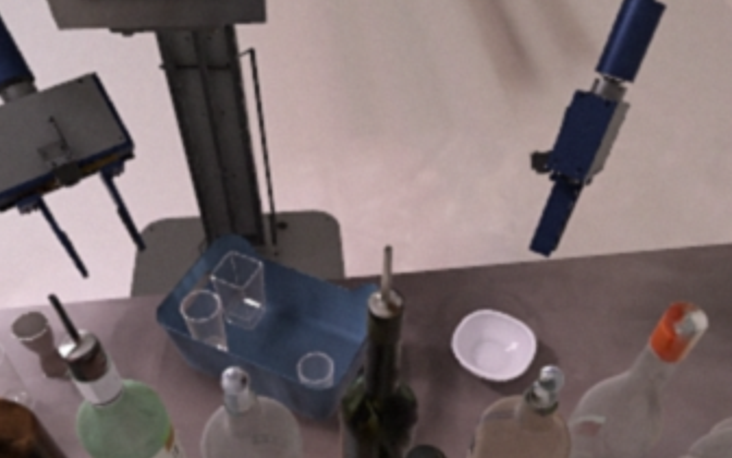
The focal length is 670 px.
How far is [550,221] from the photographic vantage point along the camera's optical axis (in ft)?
2.594

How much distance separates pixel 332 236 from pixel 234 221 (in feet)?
0.892

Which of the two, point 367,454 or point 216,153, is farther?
point 216,153

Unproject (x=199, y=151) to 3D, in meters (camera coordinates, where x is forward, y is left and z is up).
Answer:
(1.479, 0.358, 0.153)

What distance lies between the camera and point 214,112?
1389 millimetres

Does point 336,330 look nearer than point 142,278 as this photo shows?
Yes

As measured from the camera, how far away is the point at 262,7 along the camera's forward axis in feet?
3.174

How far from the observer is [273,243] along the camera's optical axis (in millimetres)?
1629

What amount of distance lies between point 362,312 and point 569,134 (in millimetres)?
320

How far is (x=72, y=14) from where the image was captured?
947mm

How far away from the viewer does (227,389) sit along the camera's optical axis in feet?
1.571

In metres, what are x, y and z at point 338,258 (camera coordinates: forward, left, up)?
(1.687, 0.070, -0.084)

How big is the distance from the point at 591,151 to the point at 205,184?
102.1 cm

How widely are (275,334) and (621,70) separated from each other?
511mm

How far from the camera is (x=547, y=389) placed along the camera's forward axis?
50.9 centimetres

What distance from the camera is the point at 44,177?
701 millimetres
